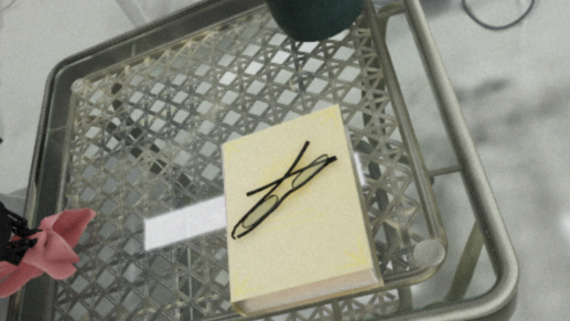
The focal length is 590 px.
What distance is the black framed eyeglasses at column 264, row 212 from the camera at, in centimetres? Roughly is fine.
66 cm
How much extra distance from the camera does the pink cloth at column 58, row 239 have compared with the pale yellow book at column 273, row 271, in centimetres? Roughly is fine.
13 cm
How far away from the viewer does the spot at column 331, row 109 sit, in centimetres? Roughly is fine.
73 cm
How far is the spot at column 376, row 267 from me, looking through this camera, in centimetres? Roughly is fine.
64 cm
